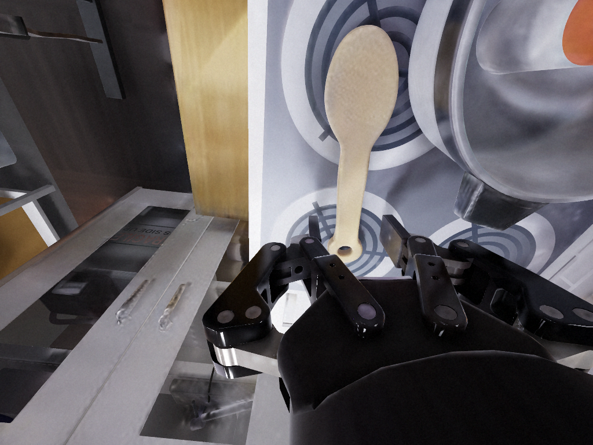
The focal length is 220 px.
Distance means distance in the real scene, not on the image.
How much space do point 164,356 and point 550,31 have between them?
2.296 ft

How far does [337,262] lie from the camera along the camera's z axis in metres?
0.098

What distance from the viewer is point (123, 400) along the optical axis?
1.460ft

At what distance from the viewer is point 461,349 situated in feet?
0.220

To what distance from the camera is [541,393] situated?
0.107 feet

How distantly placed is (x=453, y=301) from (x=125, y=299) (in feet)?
2.577

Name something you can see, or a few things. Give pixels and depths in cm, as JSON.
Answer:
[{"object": "wooden spoon", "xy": [356, 68], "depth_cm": 12.0}]

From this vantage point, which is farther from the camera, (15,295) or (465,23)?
(15,295)

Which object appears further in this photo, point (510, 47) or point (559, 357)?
point (510, 47)

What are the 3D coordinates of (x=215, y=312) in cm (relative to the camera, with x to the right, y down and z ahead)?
(-2.9, 3.2, 8.0)

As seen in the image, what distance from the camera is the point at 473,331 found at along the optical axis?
7.2cm

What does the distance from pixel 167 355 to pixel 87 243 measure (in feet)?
1.834

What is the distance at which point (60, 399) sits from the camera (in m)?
0.437

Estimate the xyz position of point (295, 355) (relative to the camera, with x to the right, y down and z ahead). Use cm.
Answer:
(0.0, 4.0, 6.7)

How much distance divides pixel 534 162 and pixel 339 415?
0.167m

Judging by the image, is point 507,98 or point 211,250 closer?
point 507,98

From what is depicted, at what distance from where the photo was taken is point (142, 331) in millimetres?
557

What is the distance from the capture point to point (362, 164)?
0.480 feet
